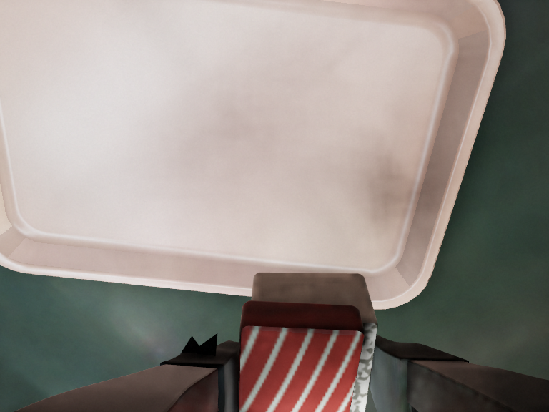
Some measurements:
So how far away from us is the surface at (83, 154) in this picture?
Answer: 20.5 centimetres
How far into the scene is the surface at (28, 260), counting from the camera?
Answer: 22.1 centimetres
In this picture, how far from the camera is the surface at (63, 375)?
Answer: 27.1 centimetres
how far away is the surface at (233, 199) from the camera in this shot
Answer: 21.3 centimetres
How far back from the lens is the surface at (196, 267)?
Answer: 22.6 centimetres
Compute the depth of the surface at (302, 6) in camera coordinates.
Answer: 17.5 centimetres
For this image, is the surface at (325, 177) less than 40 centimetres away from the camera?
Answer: yep
